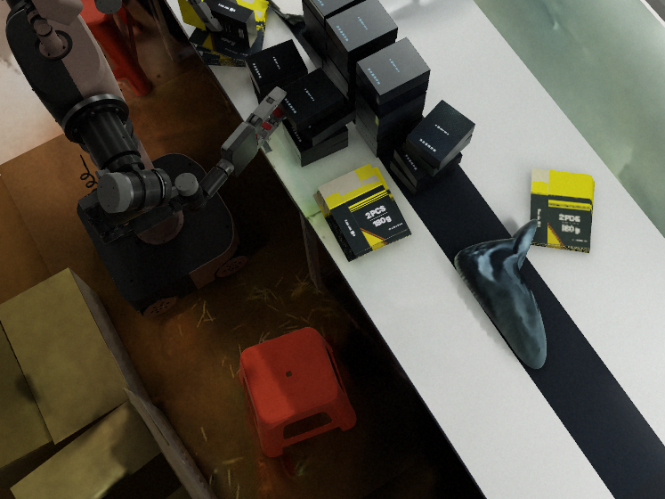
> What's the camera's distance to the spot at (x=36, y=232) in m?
Around 3.25 m.
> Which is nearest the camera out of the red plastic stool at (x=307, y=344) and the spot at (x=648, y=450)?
The spot at (x=648, y=450).
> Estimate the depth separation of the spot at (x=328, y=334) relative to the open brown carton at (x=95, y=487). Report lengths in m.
Around 0.55 m.
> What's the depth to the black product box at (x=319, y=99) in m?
Around 2.33 m.
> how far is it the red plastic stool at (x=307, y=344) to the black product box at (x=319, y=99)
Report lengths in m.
Around 0.80 m.
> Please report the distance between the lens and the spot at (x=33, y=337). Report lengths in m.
Around 2.73 m.
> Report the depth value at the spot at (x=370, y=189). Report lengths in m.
Around 2.41 m.
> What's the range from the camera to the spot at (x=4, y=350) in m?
Around 2.72 m.
